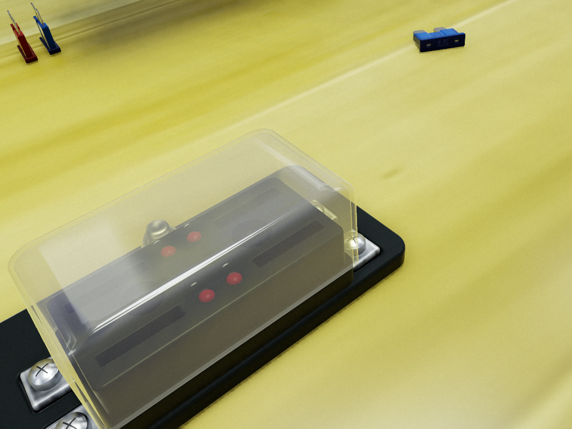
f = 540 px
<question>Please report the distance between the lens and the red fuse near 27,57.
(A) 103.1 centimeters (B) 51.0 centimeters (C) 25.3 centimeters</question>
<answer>(C) 25.3 centimeters</answer>
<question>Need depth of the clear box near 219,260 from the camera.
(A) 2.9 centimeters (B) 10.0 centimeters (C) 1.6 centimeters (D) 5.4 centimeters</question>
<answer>(B) 10.0 centimeters</answer>
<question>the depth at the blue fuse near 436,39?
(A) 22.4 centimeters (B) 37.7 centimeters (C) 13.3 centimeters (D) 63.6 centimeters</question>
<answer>(A) 22.4 centimeters</answer>
